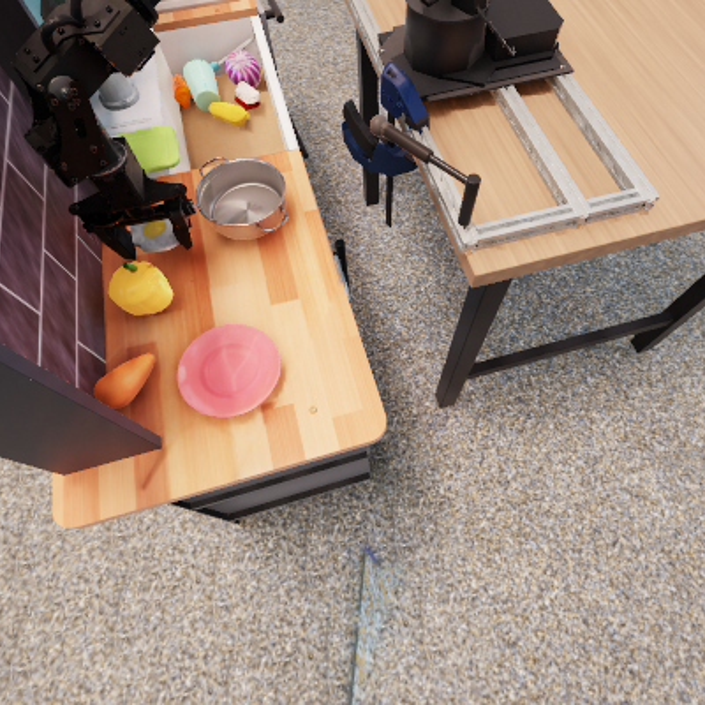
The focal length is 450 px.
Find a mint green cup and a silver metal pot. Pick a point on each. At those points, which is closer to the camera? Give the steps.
Mint green cup: pixel (198, 71), depth ≈ 69.8 cm
Silver metal pot: pixel (240, 207), depth ≈ 51.9 cm
Depths: 51.9 < 69.8
Closer: silver metal pot
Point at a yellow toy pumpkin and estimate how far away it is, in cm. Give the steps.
Location: (131, 291)
Edges: (121, 308), (158, 271)
Size in the image = √((158 - 121)² + (308 - 271)²) = 52 px
Actual size ≈ 4.9 cm
Distance = focal length × actual size / size in the image = 450 × 4.9 / 52 = 42.4 cm
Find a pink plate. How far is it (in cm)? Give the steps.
Location: (221, 372)
Edges: (178, 371), (280, 371)
Size in the image = 280 - 178 = 102 px
Actual size ≈ 9.5 cm
Distance = focal length × actual size / size in the image = 450 × 9.5 / 102 = 41.9 cm
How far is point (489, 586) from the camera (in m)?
0.824
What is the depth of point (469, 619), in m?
0.802
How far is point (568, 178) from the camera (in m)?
0.513
